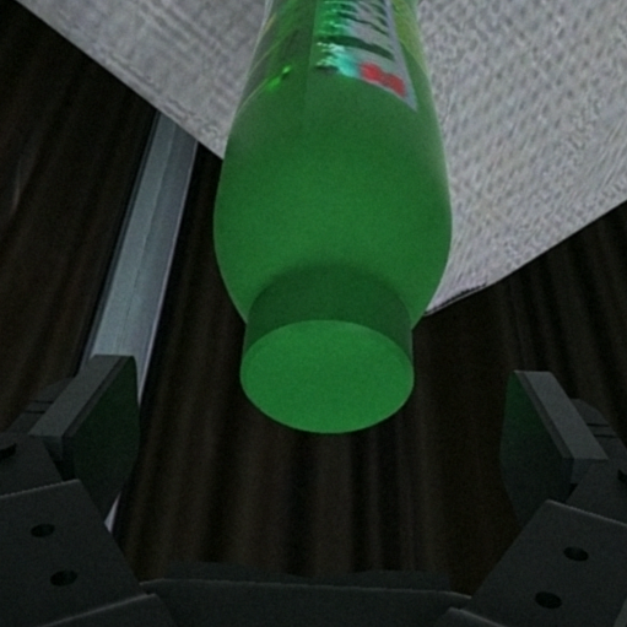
The distance between the lens and the point at 560,225 is 538 mm.
The distance between the lens and the point at 79,115 is 627 mm.
The distance between the lens and the point at 507,317 is 649 mm.
The distance between the lens and the point at 162,484 is 485 mm.
The distance between the lens and the point at 501,550 is 502 mm.
